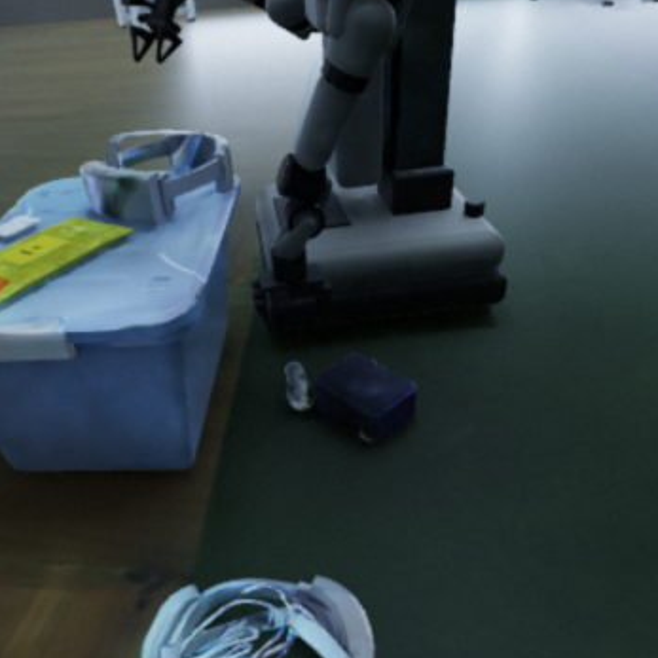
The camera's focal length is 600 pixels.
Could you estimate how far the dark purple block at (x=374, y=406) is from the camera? Maybe 977 millimeters.
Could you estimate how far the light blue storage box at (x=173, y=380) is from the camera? Maybe 828 millimeters.
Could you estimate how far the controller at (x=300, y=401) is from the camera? Maybe 1057 millimeters.
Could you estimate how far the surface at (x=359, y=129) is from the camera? Maybe 1210 millimeters.
